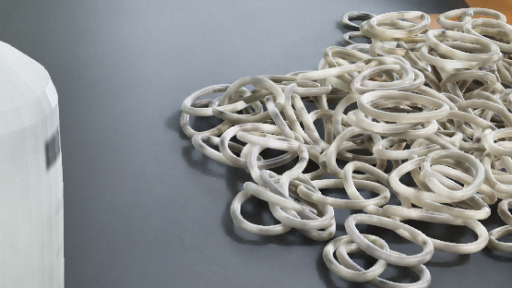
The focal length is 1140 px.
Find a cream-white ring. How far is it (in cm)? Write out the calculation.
Location: (401, 15)
Opposite edges: (367, 24), (428, 24)
Span in pixels = 428 - 367 = 61 px
Real span ≈ 2.5 cm
Distance from the camera = focal length × real span / span in pixels = 1140 × 2.5 / 61 = 46.7 cm
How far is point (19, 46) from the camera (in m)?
0.492
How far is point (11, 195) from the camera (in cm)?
23.8
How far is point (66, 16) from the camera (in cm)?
52.6
